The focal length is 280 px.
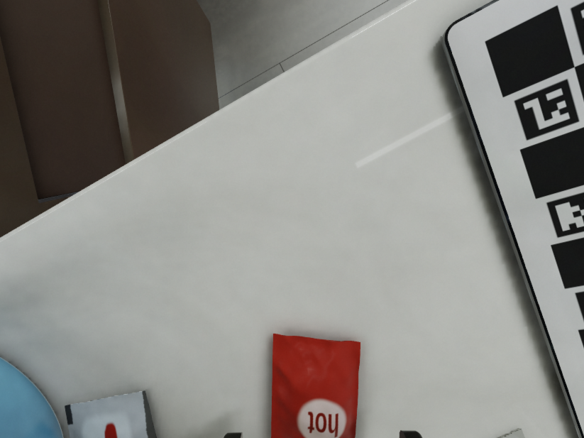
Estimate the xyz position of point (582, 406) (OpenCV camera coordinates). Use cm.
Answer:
(12.8, 8.1, 13.3)

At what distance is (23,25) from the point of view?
0.697 ft

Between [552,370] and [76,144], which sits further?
[76,144]

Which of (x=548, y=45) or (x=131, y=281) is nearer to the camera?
(x=548, y=45)

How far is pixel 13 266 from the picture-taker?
12.3 cm

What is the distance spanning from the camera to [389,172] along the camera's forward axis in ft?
0.38

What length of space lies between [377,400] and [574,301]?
9.2cm

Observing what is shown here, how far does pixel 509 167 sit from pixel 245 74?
935 millimetres

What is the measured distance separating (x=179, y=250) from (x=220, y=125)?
0.06 metres

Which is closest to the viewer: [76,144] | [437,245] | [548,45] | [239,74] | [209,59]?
[548,45]

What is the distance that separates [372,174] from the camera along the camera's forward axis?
115mm

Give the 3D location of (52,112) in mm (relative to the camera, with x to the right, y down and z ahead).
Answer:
(-209, -94, 238)

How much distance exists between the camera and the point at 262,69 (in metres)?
0.89

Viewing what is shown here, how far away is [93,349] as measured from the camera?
0.13 m

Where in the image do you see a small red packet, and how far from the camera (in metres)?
(299,390), 0.124 metres

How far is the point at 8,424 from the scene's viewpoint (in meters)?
0.11

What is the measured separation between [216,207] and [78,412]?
12.0 centimetres

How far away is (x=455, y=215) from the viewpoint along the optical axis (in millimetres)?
119
